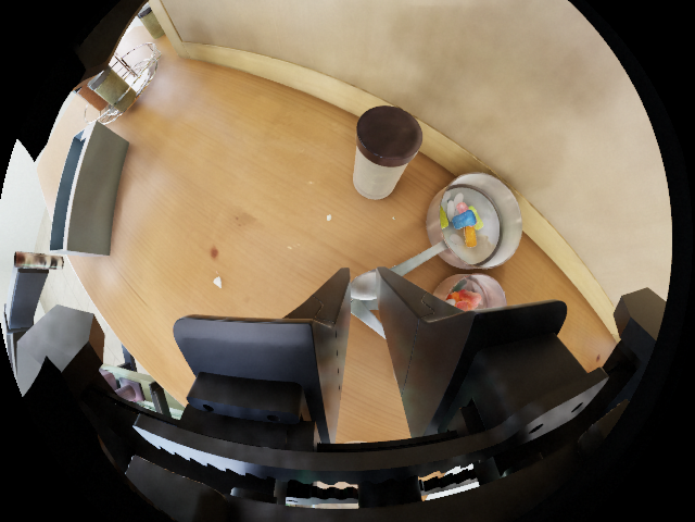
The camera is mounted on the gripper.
> Give the depth of the spot at (x=414, y=296) relative to the camera.
0.074 m
> Give the range difference of the large steel measuring cup seen at (x=489, y=194) relative to the spot at (x=581, y=149).
0.112 m
> I'd like the distance from the camera to the spot at (x=175, y=301).
0.214 m
> Who's farther from the camera here, the spice jar seen at (x=368, y=176) or the wire spice rack seen at (x=140, y=82)?
the wire spice rack
> depth of the open box seen at (x=76, y=220)
0.152 m
> How far away does the spot at (x=456, y=10) sit from the point where this was shot?
0.076 m
> Camera-to-spot at (x=297, y=145) range?
0.227 m
> does the camera sit more than 0.6 m from the spot at (x=160, y=62)
Write 1 for yes and 0 for no.
0
